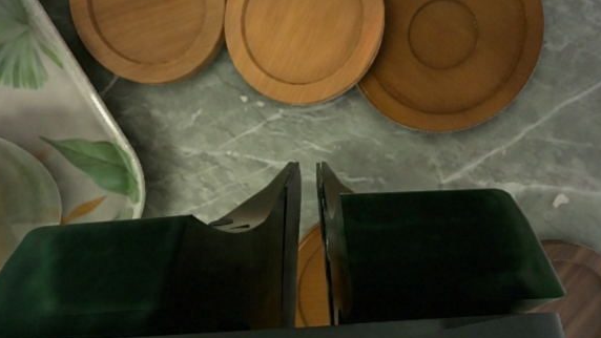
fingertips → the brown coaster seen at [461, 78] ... 3.9 inches
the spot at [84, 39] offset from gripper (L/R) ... 5.1 inches left
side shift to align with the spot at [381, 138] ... 1.8 inches right
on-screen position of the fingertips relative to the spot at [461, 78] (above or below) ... below
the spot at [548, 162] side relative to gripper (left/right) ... right
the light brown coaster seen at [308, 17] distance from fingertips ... 3.1 inches
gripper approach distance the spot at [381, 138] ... 1.2 inches
